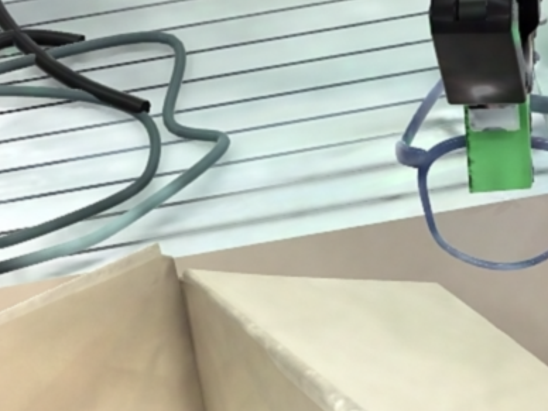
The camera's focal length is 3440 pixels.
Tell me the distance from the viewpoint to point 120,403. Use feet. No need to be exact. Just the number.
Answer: 4
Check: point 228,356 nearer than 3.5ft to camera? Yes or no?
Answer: No.
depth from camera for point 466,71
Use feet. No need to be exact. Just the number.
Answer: 4
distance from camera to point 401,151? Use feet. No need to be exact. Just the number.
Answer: 4
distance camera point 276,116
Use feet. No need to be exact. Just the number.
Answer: 6
